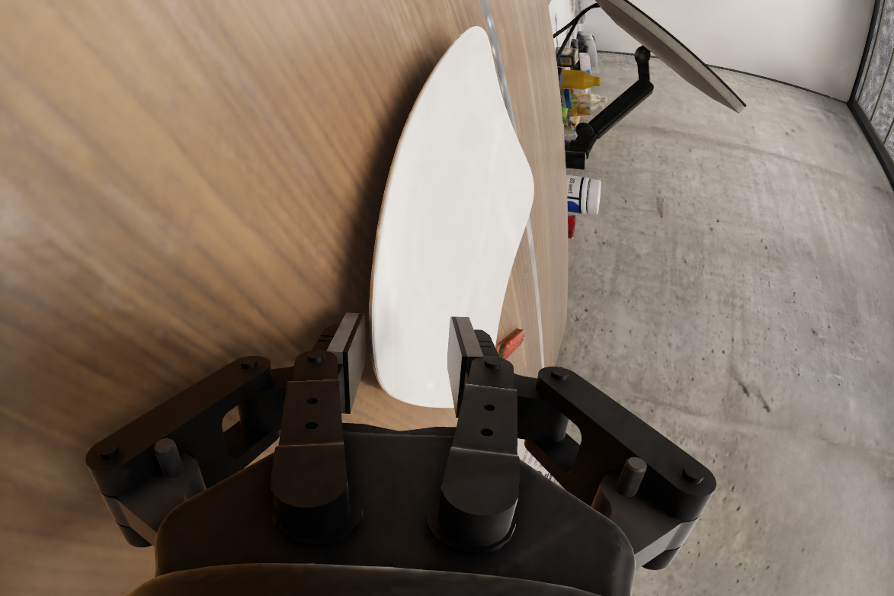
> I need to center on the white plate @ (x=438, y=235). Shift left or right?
Right
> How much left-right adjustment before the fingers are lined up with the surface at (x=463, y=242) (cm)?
3.5 cm right
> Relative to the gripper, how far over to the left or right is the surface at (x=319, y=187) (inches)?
1.3 in left
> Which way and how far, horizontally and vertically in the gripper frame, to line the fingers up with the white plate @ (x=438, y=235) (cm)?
1.6 cm right, 2.5 cm up
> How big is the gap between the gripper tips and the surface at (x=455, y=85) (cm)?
14.4 cm
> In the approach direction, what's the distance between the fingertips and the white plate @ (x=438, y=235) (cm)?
9.7 cm
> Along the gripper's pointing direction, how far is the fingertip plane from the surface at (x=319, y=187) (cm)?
1.4 cm
